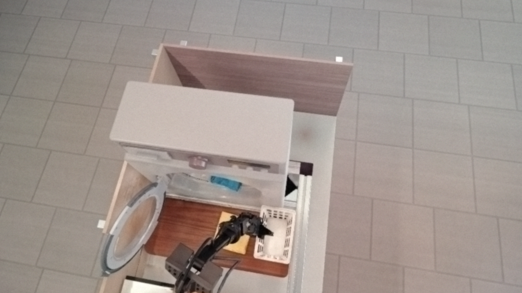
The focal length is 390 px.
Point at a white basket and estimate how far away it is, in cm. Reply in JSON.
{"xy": [281, 225], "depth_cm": 118.9}
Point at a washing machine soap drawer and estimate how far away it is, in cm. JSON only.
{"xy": [162, 155], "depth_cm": 86.6}
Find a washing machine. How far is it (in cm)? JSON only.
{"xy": [254, 149], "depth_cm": 80.3}
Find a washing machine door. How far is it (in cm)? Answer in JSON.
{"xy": [144, 209], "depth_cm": 102.5}
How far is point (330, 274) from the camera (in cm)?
191.5
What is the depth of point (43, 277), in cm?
200.4
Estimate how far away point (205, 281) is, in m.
0.733
